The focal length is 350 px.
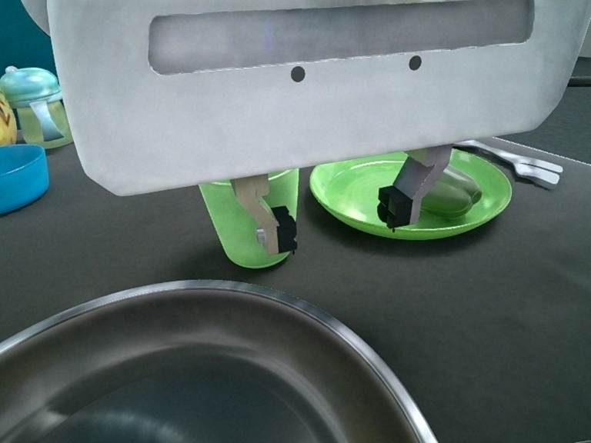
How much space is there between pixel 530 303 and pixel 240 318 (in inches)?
7.48

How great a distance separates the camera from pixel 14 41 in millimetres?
597

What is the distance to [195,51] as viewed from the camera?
4.34 inches

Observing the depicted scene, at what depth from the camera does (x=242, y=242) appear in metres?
0.26

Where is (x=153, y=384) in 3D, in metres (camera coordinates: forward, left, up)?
(0.200, 0.080, -0.092)

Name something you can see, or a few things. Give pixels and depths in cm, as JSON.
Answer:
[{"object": "grey cutlery", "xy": [529, 169], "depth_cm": 37.6}]

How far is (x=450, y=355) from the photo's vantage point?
0.21 metres

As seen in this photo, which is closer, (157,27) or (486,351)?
(157,27)

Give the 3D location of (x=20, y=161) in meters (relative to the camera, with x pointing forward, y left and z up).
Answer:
(0.448, 0.347, 0.076)

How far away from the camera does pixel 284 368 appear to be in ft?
0.65

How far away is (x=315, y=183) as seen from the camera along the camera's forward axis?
1.199 feet

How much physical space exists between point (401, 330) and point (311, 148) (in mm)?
145

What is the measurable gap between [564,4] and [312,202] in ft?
0.83

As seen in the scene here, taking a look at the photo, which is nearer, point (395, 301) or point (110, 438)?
point (110, 438)

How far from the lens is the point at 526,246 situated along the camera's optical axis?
0.932 feet

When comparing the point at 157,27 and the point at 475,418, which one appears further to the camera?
the point at 475,418

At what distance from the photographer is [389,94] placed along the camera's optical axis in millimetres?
134

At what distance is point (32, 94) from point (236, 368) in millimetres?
533
